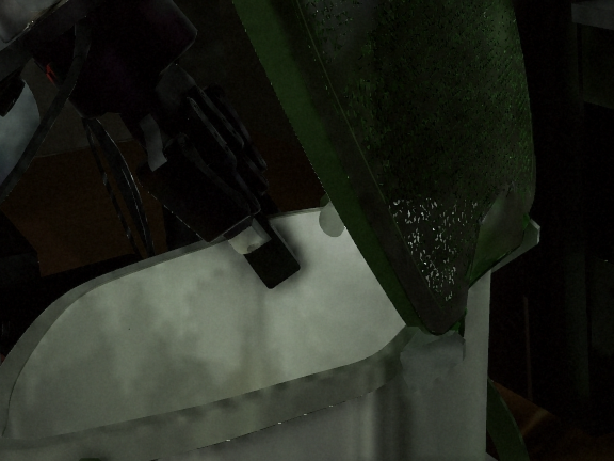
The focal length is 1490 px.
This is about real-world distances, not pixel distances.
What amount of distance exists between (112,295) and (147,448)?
0.186 meters

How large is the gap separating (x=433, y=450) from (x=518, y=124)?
14.8 cm

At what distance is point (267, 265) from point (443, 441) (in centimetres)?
17.4

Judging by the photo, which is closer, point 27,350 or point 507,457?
point 27,350

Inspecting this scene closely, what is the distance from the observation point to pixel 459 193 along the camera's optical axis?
1.836 ft

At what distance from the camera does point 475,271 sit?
0.650m

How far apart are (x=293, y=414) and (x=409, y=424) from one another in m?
0.060

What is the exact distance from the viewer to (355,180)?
0.487m

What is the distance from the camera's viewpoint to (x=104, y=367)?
0.721 metres

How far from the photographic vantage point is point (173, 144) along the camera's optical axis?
713mm

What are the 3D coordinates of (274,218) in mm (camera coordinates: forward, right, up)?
(787, -17, 6)

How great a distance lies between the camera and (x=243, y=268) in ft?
2.587

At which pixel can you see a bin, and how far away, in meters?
(184, 332), 0.766 meters

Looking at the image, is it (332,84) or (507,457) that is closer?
(332,84)

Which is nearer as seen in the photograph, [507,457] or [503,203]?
[503,203]

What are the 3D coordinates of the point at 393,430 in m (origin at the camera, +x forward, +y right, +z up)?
(0.568, 0.033, -0.076)

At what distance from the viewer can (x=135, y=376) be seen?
29.21 inches

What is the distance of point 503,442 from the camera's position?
75.3cm
